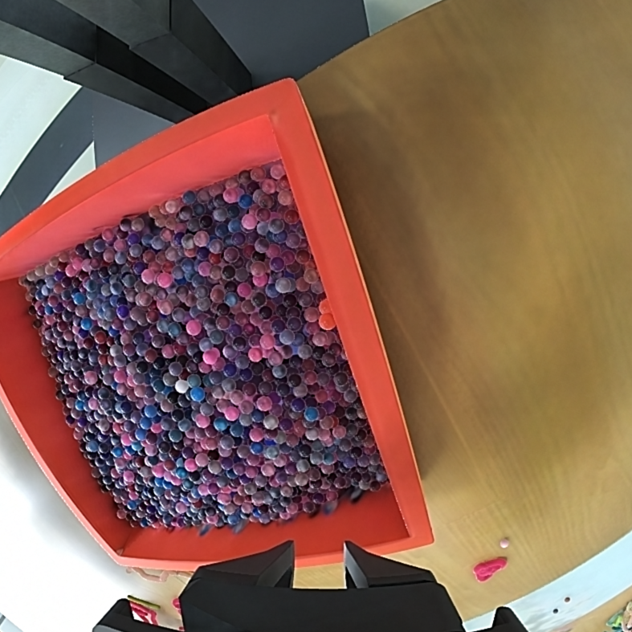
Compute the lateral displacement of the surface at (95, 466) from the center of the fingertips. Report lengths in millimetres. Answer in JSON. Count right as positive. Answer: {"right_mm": -162}
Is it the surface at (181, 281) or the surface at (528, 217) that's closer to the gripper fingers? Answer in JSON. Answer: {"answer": "surface at (181, 281)"}
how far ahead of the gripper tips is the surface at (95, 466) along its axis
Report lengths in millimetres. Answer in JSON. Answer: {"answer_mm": 62}
